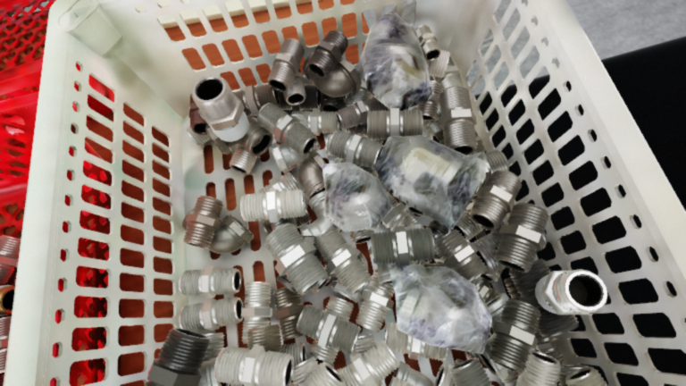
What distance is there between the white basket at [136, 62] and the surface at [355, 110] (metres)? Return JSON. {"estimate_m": 0.177}
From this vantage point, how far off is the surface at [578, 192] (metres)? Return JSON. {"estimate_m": 0.210}
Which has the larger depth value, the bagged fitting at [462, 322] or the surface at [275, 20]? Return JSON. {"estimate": "surface at [275, 20]"}
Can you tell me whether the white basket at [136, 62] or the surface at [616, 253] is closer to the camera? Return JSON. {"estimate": "white basket at [136, 62]"}
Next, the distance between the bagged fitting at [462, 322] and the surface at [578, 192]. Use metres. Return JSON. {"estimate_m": 0.101}
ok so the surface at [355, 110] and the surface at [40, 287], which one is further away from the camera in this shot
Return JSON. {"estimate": "surface at [355, 110]"}
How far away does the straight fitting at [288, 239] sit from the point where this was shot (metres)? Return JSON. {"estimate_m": 0.225}
